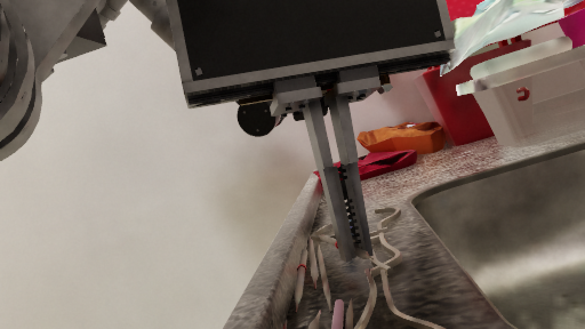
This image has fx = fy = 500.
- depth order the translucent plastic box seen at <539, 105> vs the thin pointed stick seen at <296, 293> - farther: The translucent plastic box.
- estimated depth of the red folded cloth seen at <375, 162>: 72.6 cm.
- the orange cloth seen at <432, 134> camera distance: 77.5 cm.
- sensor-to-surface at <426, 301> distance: 23.6 cm.
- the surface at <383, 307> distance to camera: 24.4 cm.
